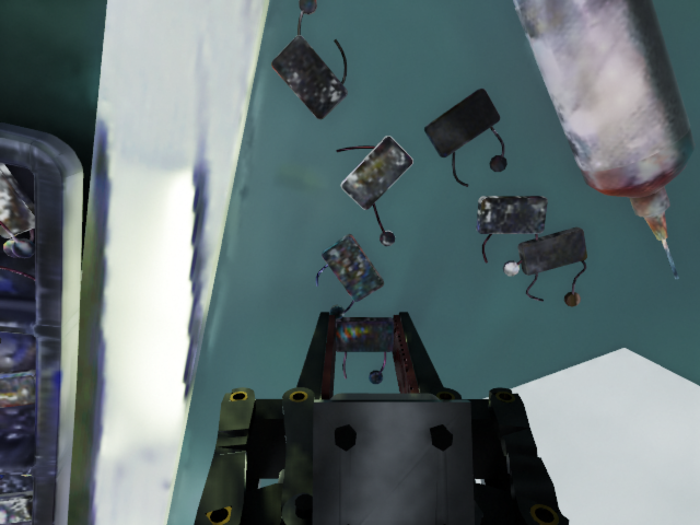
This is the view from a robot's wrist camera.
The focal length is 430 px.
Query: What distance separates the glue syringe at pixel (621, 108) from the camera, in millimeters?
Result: Approximately 155 millimeters.
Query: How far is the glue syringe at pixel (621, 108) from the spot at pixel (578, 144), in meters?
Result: Approximately 0.021 meters.
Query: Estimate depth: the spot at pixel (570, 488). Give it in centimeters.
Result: Somewhere near 25.1 centimeters.
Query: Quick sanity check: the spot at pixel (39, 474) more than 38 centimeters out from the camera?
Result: no
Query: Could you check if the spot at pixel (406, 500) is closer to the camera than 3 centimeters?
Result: no
